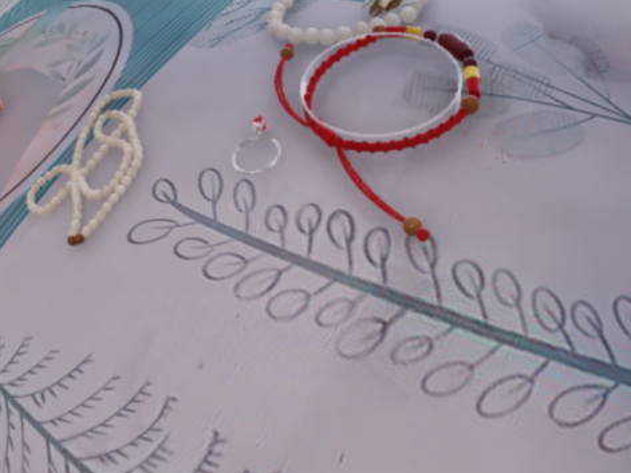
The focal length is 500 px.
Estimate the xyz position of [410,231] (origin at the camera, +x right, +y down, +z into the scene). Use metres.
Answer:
(0.027, -0.002, 0.142)

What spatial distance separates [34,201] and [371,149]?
0.141 m

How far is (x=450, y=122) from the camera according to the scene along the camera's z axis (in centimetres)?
15.8

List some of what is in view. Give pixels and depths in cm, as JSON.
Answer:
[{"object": "red cord bracelet", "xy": [382, 35], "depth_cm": 18.7}, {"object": "flower hair clip", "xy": [386, 3], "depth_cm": 20.6}, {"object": "cream bead necklace", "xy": [77, 178], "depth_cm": 18.6}, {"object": "white pearl bracelet", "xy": [295, 36], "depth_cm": 20.4}]

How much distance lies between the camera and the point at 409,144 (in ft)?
0.518

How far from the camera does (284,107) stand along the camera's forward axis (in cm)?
18.1

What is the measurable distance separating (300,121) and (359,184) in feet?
0.122

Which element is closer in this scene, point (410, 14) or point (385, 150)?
point (385, 150)

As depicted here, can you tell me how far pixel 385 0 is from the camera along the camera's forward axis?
0.206 meters

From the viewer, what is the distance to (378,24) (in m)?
0.189

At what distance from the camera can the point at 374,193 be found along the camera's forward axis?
0.152 meters

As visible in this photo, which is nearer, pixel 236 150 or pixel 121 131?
pixel 236 150

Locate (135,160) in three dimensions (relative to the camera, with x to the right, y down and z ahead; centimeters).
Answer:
(-7.0, -2.9, 18.4)

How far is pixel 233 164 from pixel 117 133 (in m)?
0.063

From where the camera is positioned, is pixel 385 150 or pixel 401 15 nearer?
pixel 385 150

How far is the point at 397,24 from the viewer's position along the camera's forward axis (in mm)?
199

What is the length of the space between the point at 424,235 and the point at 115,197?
11.2cm

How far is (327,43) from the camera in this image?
0.660ft
